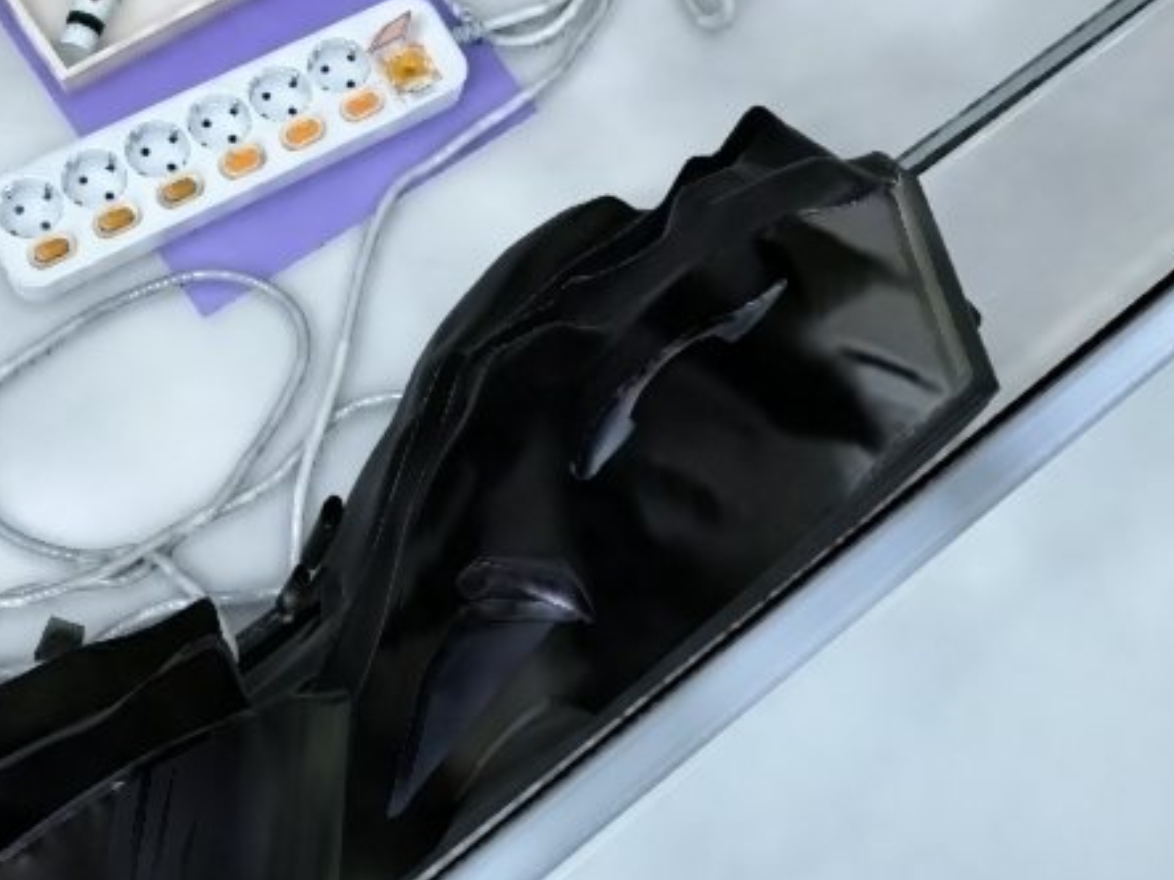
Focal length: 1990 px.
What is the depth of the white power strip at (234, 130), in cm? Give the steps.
Actual size ≈ 8.0 cm
Edge pixels: (211, 80), (265, 195)
Apparent size = √((265 - 211)² + (195 - 80)²) = 127 px
Distance = focal length × actual size / apparent size = 1990 × 8.0 / 127 = 125.4 cm
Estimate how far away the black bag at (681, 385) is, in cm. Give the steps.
Actual size ≈ 37.6 cm
Edge pixels: (312, 684), (924, 190)
Apparent size = √((924 - 312)² + (684 - 190)²) = 786 px
Distance = focal length × actual size / apparent size = 1990 × 37.6 / 786 = 95.2 cm
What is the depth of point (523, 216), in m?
1.299
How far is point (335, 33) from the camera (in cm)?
127.7
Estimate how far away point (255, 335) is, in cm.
124.0
